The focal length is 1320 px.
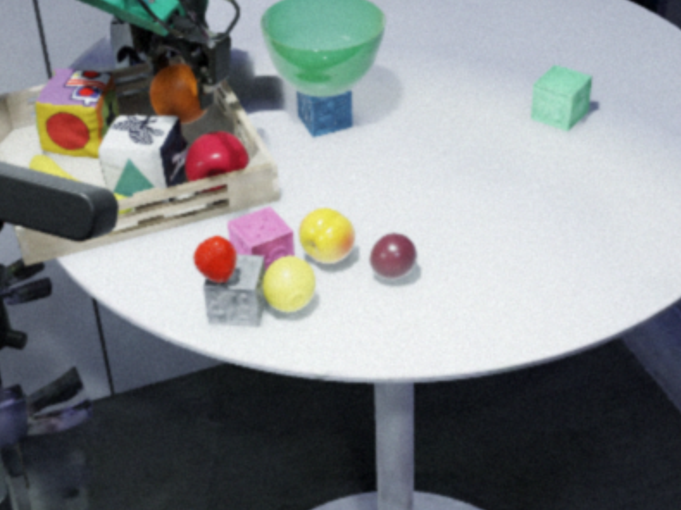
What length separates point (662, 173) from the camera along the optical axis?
1.567 meters

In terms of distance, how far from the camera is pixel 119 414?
2757 mm

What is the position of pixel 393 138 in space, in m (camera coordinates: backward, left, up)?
(-1.641, -0.066, 0.144)

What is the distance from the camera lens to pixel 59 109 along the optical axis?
62.16 inches

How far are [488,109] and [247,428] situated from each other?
1226 mm

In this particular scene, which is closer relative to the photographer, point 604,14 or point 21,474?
point 21,474

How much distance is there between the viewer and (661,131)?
163.4 cm

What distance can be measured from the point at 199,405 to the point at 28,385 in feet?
1.153

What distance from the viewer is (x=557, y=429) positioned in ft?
8.815

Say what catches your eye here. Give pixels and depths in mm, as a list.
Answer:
- green block [557, 109]: 1631 mm
- yellow fruit [331, 245]: 1419 mm
- red fruit [199, 164]: 1505 mm
- green bowl [338, 50]: 1541 mm

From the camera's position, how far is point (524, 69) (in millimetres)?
1755

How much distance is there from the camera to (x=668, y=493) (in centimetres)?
254.9

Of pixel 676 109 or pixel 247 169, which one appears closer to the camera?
pixel 247 169

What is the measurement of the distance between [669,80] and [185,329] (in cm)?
75.0

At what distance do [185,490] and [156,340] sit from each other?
33.9 cm

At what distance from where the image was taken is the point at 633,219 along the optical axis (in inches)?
59.05

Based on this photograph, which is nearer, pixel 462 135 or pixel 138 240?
pixel 138 240

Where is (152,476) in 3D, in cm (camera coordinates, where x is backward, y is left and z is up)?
(-262.2, 37.4, -44.1)
